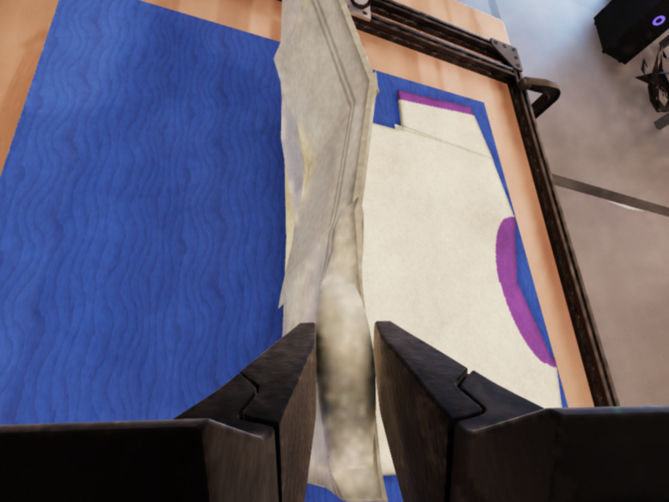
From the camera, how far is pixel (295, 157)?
25.6 cm
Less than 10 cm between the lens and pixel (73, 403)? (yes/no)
no
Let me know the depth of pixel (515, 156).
66.0 cm
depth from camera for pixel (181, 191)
33.1 cm
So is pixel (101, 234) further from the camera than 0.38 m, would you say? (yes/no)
no
